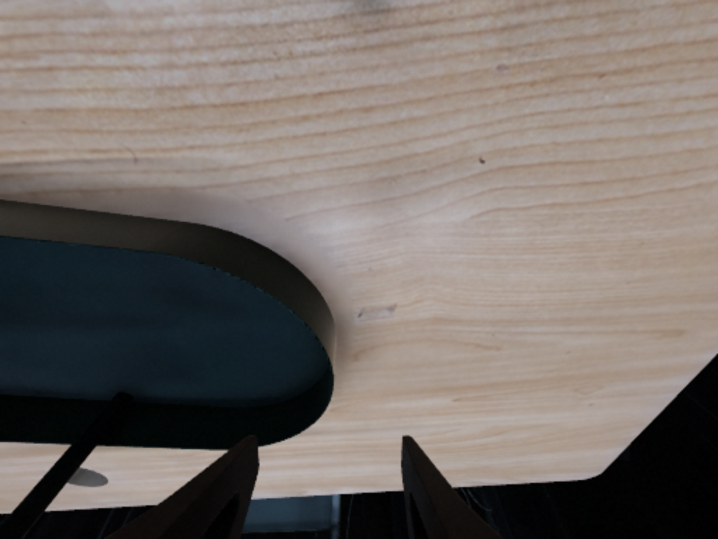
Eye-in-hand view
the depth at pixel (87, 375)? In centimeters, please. I'd say 17.5 cm.
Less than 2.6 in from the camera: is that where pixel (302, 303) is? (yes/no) No
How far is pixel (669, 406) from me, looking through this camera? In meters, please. Maybe 0.942 m.
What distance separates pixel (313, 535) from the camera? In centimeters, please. It's 145.4 cm away.
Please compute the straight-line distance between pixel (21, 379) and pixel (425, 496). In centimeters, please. Looks like 27.4 cm.
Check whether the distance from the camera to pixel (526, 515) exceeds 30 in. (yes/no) Yes
